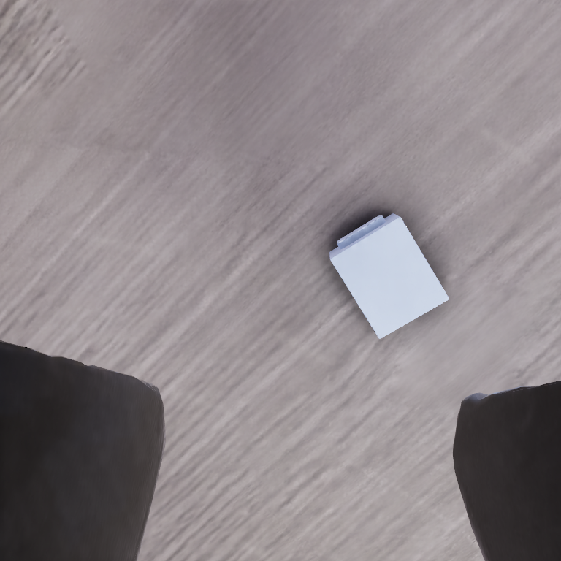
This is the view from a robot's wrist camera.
Q1. distance pixel (204, 22) and the light blue toy brick at (371, 277)
(a) 7.9 centimetres (b) 4.5 centimetres
A1. a

Q2. How far is the light blue toy brick at (371, 277) from where the picture was taken?
(a) 14.4 centimetres (b) 9.8 centimetres (c) 31.4 centimetres (d) 21.3 centimetres
A2. a

Q3. If I'm looking through this camera, how far away is pixel (264, 242)?
(a) 15.9 centimetres (b) 9.8 centimetres
A3. a

Q4. From where this photo was taken, how far away is pixel (139, 88)?
(a) 66.3 centimetres (b) 15.4 centimetres (c) 32.0 centimetres (d) 137.5 centimetres
A4. b

Q5. What is the distance between the camera and pixel (132, 153)?
(a) 15.7 centimetres (b) 30.5 centimetres
A5. a

Q6. Is pixel (225, 501) further away from the camera than pixel (204, 22)?
(a) No (b) Yes
A6. b

